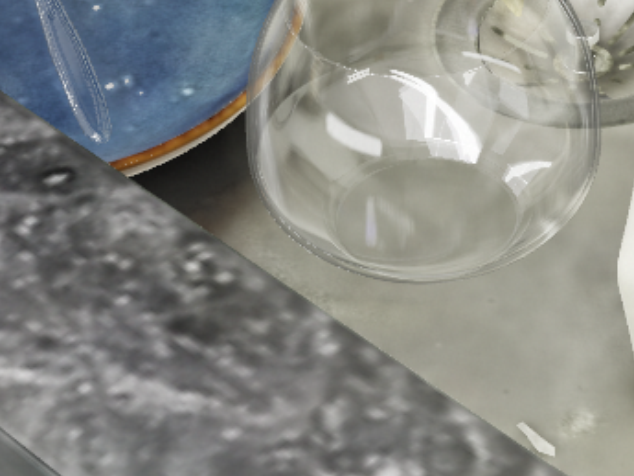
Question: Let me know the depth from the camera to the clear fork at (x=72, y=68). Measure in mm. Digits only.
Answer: 923

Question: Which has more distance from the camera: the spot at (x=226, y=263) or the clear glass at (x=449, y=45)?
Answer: clear glass at (x=449, y=45)

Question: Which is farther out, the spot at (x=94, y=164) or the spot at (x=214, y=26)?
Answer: spot at (x=214, y=26)

